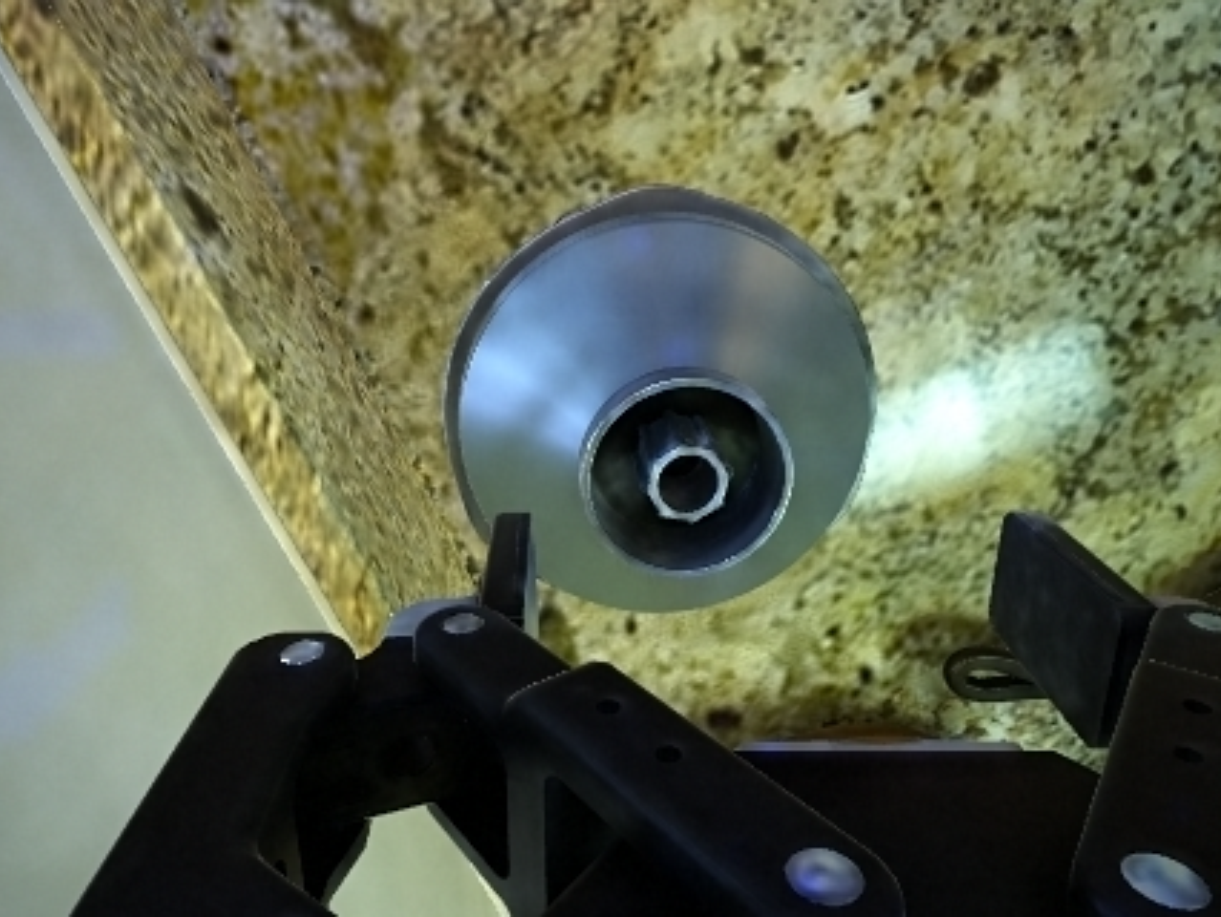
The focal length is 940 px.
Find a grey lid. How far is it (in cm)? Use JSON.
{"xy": [609, 394], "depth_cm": 24.5}
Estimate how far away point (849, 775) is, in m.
0.091
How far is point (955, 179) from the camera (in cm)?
38.2
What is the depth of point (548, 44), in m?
0.359
